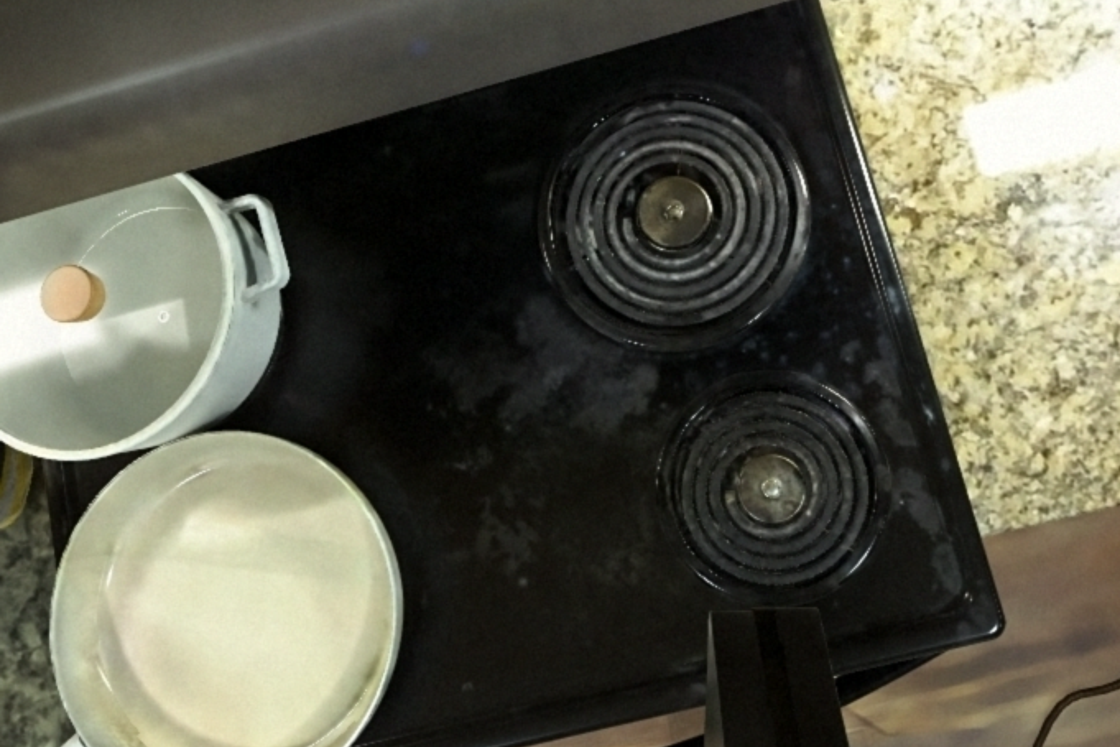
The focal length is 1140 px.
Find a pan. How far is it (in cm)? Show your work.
Location: (262, 543)
Endpoints: (49, 623), (378, 704)
Span in the image = sqrt((378 - 49)^2 + (704 - 623)^2) = 339 px
Real span: about 27.5 cm
Distance = focal length * real span / span in the image = 1140 * 27.5 / 339 = 92.5 cm
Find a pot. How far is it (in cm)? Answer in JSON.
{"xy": [255, 310], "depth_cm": 90.7}
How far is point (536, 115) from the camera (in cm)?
98.5
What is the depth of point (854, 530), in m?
0.877
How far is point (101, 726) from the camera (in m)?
0.904
